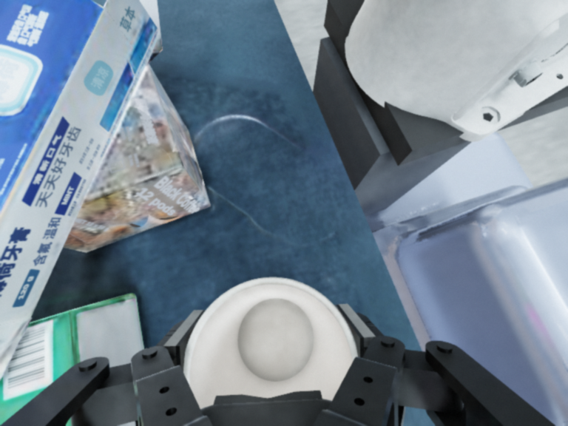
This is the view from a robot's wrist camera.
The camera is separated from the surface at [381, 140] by 0.241 meters.
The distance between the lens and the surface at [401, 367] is 0.089 meters.
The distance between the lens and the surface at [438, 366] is 0.088 meters.
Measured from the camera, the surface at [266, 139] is 0.239 meters away.
